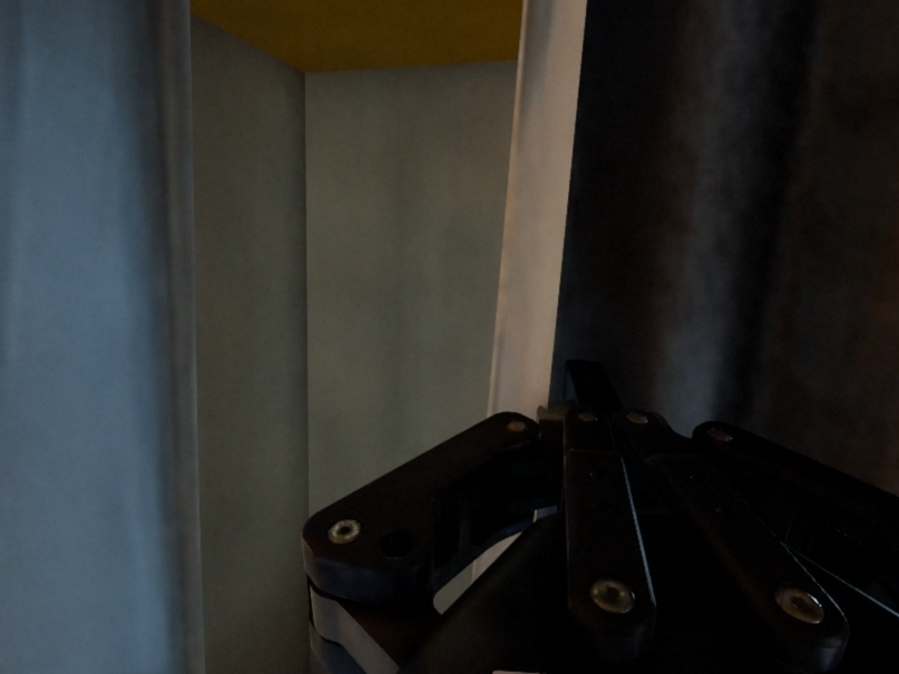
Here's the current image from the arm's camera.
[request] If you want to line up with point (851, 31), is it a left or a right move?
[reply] Right
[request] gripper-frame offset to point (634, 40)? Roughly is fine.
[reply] 2 centimeters to the right, 12 centimeters up, 4 centimeters forward
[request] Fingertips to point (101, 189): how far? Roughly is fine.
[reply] 20 centimeters
